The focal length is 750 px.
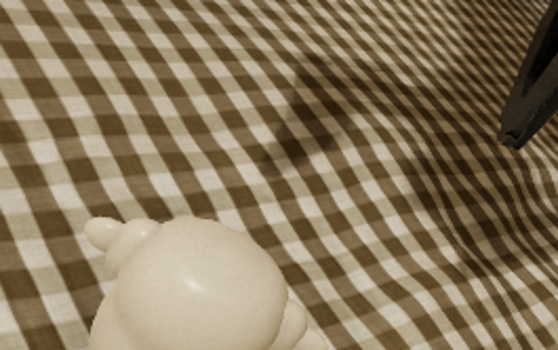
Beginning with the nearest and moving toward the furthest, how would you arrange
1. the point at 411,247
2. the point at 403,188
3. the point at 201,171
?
the point at 201,171 < the point at 411,247 < the point at 403,188

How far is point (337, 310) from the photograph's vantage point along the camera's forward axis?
0.943 feet

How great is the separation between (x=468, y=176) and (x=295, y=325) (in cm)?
22.0

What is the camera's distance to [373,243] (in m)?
0.324

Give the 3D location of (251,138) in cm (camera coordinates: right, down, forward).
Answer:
(-1.1, -1.6, 33.7)

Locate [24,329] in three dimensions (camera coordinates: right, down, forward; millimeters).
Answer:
(-74, 46, 235)

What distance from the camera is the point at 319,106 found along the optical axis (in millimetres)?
372

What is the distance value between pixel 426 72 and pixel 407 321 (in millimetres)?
215

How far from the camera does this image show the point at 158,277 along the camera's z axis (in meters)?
0.199

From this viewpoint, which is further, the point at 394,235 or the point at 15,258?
the point at 394,235

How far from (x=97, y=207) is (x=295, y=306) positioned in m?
0.098

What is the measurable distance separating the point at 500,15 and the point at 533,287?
33.0cm

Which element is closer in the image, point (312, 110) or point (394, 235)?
point (394, 235)

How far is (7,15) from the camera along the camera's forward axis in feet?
1.066

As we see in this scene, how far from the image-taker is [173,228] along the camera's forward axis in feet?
0.683

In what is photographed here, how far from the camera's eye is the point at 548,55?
221 mm

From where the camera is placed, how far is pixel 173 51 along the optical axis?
358 millimetres
